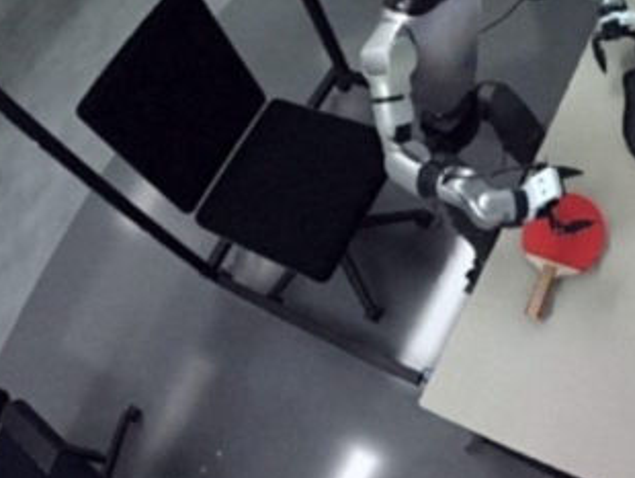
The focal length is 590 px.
please estimate depth for pixel [244, 421]
Report lengths in metres. No need to be exact.
1.9m
distance camera pixel [582, 437]
Report lengths in metres. No need to be exact.
0.9m
Depth to pixel [615, 331], please. Report lengths in metres. No need to be exact.
0.9m
Find the real distance, not the image one, between pixel [615, 331] and pixel [232, 440]. Report lengths in metres. No need to be exact.
1.4m
At what distance from the camera does pixel [318, 275] appear? Report lengths in metres. No need to be exact.
1.5m
quick q: pixel [232, 440] farther from cam than pixel [509, 1]? Reply YES or NO.
NO
How far does the camera sit from pixel [357, 175]? Report lengths in metres. No need to be exact.
1.6m
